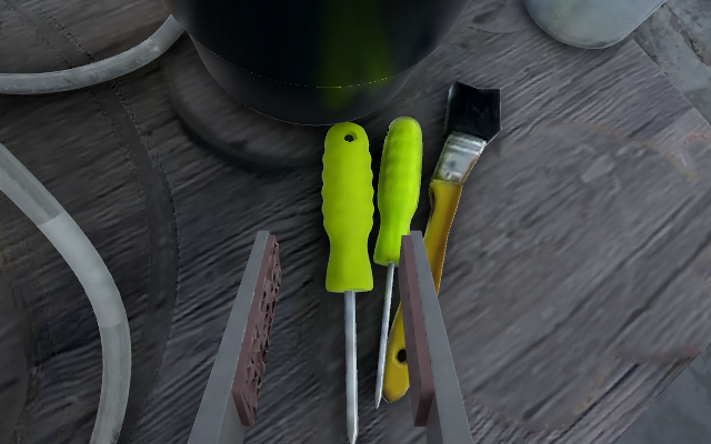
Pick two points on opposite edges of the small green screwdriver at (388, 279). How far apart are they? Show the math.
True size ≈ 13.5 cm
Edges: (375, 399), (406, 116)
Size in pixels = sqrt((406 - 375)^2 + (399 - 116)^2) = 285 px
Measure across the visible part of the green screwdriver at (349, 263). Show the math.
True size ≈ 14.2 cm
Edges: (345, 122), (356, 440)
Size in pixels = sqrt((356 - 345)^2 + (440 - 122)^2) = 318 px
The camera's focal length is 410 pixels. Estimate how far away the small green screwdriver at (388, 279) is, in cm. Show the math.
Distance = focal length * true size / size in pixels = 410 * 13.5 / 285 = 19.4 cm
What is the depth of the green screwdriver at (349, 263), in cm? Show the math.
Distance = focal length * true size / size in pixels = 410 * 14.2 / 318 = 18.3 cm
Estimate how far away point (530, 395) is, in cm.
20.1
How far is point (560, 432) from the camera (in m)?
0.20
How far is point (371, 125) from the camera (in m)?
0.23
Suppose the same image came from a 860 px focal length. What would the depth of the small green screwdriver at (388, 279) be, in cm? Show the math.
Distance = focal length * true size / size in pixels = 860 * 13.5 / 285 = 40.7 cm
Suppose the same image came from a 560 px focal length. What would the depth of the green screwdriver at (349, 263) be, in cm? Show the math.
Distance = focal length * true size / size in pixels = 560 * 14.2 / 318 = 25.0 cm
